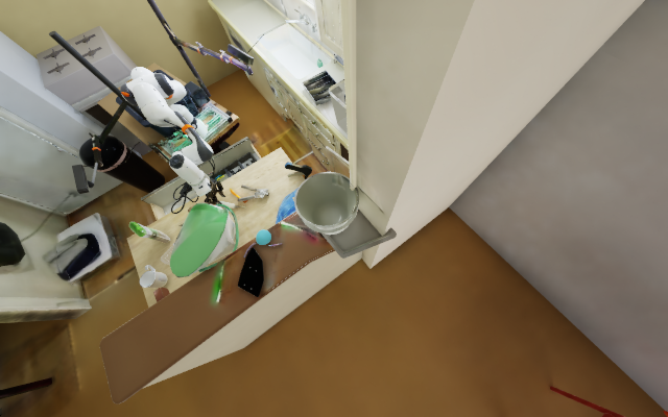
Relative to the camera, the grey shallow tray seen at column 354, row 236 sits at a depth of 1.071m.
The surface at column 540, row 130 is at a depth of 1.146m.
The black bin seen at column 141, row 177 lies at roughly 2.311m from the camera.
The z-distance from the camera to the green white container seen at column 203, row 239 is 1.052m.
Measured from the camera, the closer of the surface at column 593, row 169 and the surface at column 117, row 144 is the surface at column 593, row 169.
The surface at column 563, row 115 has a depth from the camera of 1.032m.
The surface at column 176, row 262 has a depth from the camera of 1.062m.
